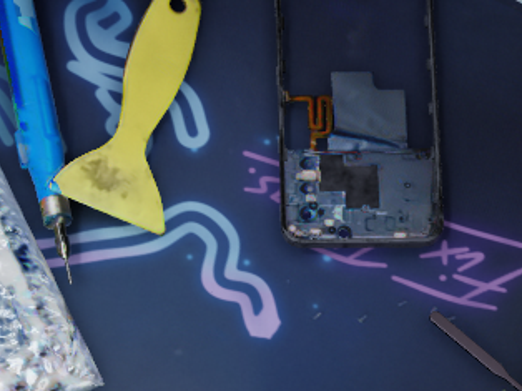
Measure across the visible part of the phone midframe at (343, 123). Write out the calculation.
Physical size: about 7.6 cm
Opposite edges: (277, 125), (438, 121)
Size in pixels = sqrt((438 - 277)^2 + (125 - 121)^2) = 161 px
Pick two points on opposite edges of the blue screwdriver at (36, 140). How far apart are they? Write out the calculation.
Physical size: about 2.1 cm
Opposite edges: (16, 145), (61, 136)
Size in pixels = sqrt((61 - 16)^2 + (145 - 136)^2) = 46 px
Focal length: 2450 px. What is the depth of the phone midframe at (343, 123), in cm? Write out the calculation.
Depth = focal length * physical size / size in pixels = 2450 * 7.6 / 161 = 115.7 cm
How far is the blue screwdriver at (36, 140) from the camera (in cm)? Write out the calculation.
Depth = focal length * physical size / size in pixels = 2450 * 2.1 / 46 = 111.8 cm
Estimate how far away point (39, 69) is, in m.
1.156
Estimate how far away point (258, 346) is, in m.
1.124
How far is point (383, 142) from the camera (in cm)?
115.6
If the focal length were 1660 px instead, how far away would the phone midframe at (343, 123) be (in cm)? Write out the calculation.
Depth = focal length * physical size / size in pixels = 1660 * 7.6 / 161 = 78.4 cm
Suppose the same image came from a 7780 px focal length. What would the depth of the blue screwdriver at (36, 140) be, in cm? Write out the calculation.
Depth = focal length * physical size / size in pixels = 7780 * 2.1 / 46 = 355.2 cm
